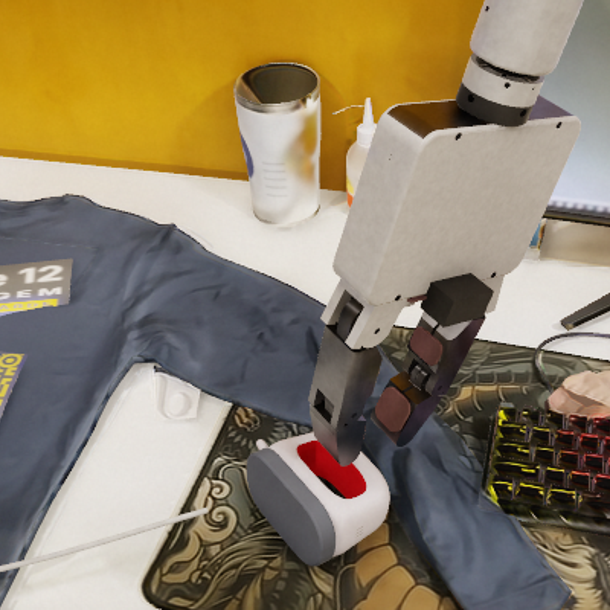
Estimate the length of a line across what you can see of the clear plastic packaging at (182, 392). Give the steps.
Physical span ≈ 4.4 cm
Edges: (154, 393), (199, 392)
Span in the image = √((199 - 154)² + (393 - 392)²) = 45 px
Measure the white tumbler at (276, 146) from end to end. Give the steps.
Physical span ≈ 18.2 cm
Edges: (276, 62), (276, 227)
Span in the image = 227 - 62 = 165 px
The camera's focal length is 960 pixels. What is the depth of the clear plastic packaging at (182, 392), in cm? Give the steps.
Distance from the camera = focal length · physical span / span in the image = 960 · 4.4 / 45 = 93.9 cm
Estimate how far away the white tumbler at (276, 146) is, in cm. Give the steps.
Distance from the camera = focal length · physical span / span in the image = 960 · 18.2 / 165 = 105.9 cm
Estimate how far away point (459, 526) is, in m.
0.77
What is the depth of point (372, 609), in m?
0.73
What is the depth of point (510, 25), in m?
0.55
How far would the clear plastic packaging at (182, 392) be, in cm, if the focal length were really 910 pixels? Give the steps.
Distance from the camera = focal length · physical span / span in the image = 910 · 4.4 / 45 = 89.0 cm
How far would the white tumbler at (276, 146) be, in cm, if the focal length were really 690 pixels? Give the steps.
Distance from the camera = focal length · physical span / span in the image = 690 · 18.2 / 165 = 76.1 cm
